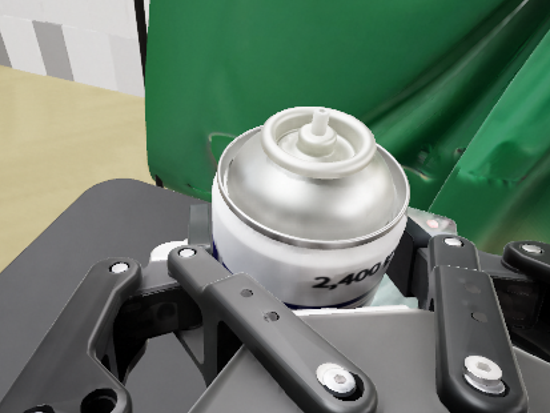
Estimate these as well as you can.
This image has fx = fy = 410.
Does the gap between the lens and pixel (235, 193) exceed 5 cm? Yes.
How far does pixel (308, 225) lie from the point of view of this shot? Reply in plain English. 11.2 cm, roughly.
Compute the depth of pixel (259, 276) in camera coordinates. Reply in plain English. 12.2 cm or so.
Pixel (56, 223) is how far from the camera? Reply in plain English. 43.3 cm, roughly.
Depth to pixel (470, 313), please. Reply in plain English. That's 9.2 cm.
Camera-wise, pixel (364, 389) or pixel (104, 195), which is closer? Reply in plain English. Pixel (364, 389) is closest.
